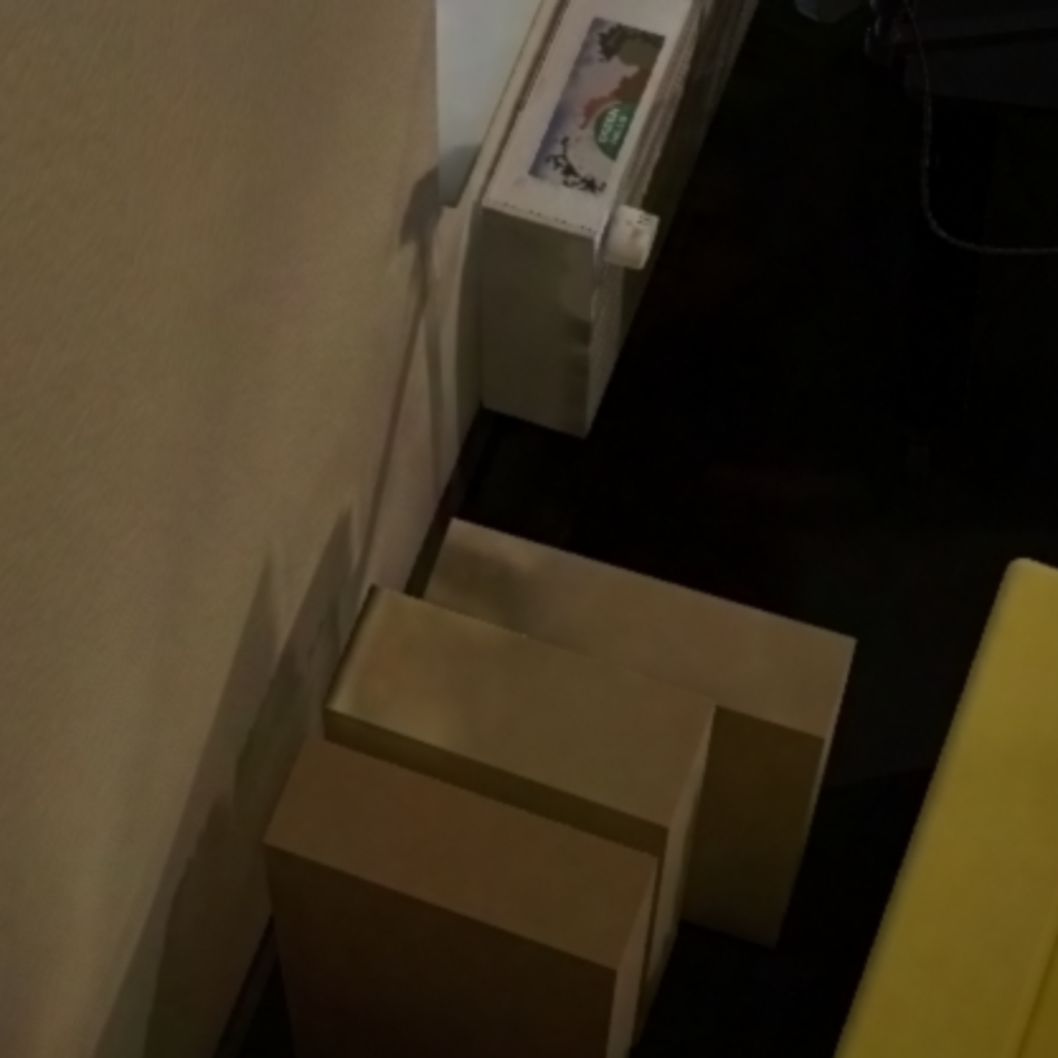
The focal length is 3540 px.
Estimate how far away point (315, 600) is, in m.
3.41
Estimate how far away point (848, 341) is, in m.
4.09
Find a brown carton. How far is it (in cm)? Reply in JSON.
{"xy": [409, 891], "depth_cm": 310.3}
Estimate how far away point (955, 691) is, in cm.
390.1
